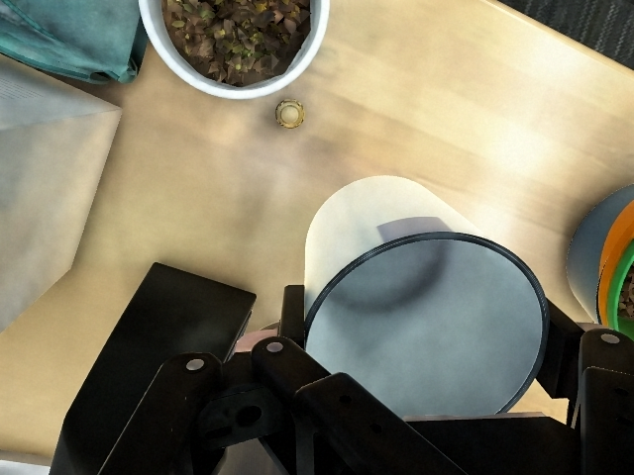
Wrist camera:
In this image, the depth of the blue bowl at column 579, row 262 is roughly 284 millimetres.
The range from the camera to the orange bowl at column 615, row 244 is 248 millimetres.
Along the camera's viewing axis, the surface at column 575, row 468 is 78 millimetres out.
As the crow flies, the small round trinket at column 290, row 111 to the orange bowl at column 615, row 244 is 192 millimetres.
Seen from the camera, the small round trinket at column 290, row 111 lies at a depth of 241 millimetres.
